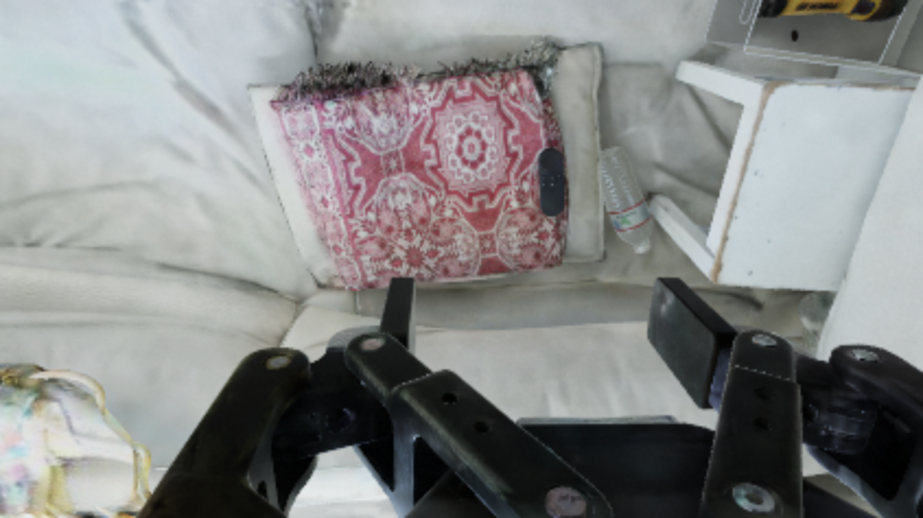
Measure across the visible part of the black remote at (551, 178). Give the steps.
Physical size ~ 11.0 cm
Edges: (551, 148), (551, 216)
Apparent size = 216 - 148 = 68 px
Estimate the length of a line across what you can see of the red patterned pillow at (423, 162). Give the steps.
Physical size ~ 36.0 cm
Edges: (412, 63), (437, 284)
Apparent size = sqrt((437 - 412)**2 + (284 - 63)**2) = 222 px
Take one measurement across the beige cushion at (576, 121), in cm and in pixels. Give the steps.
Physical size ~ 36.3 cm
Edges: (576, 46), (578, 261)
Apparent size = sqrt((578 - 576)**2 + (261 - 46)**2) = 215 px
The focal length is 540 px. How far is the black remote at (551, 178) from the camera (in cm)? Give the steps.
Depth = focal length * physical size / apparent size = 540 * 11.0 / 68 = 87.4 cm
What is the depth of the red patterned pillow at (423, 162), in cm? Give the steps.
Depth = focal length * physical size / apparent size = 540 * 36.0 / 222 = 87.6 cm
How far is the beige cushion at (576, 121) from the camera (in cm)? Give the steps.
Depth = focal length * physical size / apparent size = 540 * 36.3 / 215 = 91.2 cm
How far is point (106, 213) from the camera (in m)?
1.026
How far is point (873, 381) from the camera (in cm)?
10.7
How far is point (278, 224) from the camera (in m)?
1.034
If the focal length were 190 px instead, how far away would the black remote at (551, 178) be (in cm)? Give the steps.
Depth = focal length * physical size / apparent size = 190 * 11.0 / 68 = 30.7 cm
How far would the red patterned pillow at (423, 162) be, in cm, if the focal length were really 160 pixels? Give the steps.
Depth = focal length * physical size / apparent size = 160 * 36.0 / 222 = 25.9 cm
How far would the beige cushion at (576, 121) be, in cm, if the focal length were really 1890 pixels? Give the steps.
Depth = focal length * physical size / apparent size = 1890 * 36.3 / 215 = 319.1 cm
